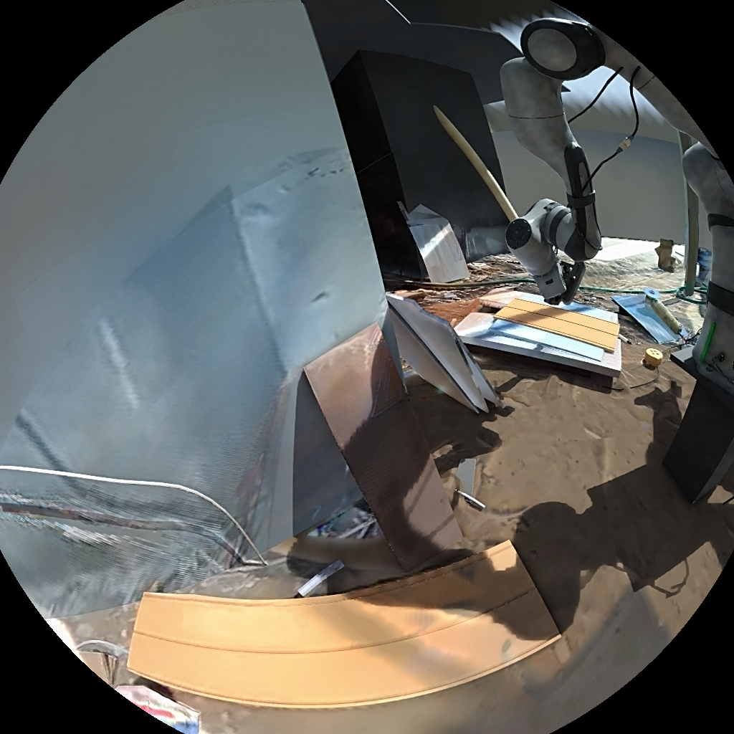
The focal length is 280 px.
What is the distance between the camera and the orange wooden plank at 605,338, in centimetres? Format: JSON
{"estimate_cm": 67.7}
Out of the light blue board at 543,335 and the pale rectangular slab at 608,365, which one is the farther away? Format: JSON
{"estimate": "light blue board"}
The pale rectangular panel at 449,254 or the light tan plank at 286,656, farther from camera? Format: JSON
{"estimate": "pale rectangular panel"}
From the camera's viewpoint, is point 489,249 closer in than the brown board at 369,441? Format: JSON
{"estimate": false}
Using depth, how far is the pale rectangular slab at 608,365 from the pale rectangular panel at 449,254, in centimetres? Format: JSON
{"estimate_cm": 124.1}
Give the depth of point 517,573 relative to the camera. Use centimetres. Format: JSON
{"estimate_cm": 31.1}
